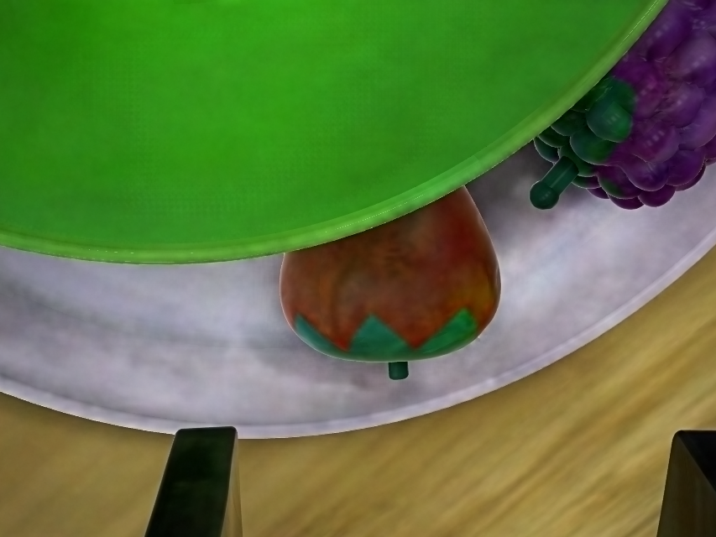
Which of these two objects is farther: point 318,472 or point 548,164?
point 318,472

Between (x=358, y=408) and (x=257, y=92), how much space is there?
78mm

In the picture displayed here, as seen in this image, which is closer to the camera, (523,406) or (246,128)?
(246,128)

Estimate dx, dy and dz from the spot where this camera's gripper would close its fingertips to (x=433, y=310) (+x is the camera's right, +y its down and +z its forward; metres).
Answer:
(0.002, -0.019, 0.048)

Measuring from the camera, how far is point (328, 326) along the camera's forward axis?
168mm

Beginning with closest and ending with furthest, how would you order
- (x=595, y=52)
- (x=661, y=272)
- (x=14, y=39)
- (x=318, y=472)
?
1. (x=595, y=52)
2. (x=14, y=39)
3. (x=661, y=272)
4. (x=318, y=472)

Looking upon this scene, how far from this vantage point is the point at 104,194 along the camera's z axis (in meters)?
0.12

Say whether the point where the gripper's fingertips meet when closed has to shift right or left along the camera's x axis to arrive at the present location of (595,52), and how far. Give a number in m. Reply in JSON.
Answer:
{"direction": "right", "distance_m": 0.021}

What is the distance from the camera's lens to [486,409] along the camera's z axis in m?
0.23

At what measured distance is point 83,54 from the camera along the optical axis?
148 mm

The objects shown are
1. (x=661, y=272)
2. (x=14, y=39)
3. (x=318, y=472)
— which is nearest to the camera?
(x=14, y=39)

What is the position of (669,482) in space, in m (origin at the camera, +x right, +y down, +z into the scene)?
(0.038, 0.026, 0.108)

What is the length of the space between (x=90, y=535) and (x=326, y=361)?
0.08 metres

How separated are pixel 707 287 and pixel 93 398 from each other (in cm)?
15.4

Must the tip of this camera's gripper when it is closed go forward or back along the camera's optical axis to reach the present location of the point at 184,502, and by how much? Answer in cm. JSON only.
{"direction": "back", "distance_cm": 2.2}

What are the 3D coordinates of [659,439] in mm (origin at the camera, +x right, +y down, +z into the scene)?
(84, 47, 244)

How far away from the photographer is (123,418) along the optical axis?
0.18 meters

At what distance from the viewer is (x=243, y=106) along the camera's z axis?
0.15 meters

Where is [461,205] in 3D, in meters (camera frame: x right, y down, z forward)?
(0.020, -0.012, 0.166)

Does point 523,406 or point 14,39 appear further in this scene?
point 523,406

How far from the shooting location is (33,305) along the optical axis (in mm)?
184

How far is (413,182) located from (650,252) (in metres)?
0.10

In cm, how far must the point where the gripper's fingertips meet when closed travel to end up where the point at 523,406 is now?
12.1

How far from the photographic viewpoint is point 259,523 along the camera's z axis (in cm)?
22.5

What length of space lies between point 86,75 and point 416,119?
0.186 ft

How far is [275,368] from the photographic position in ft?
0.65

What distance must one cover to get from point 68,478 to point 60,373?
0.139 feet
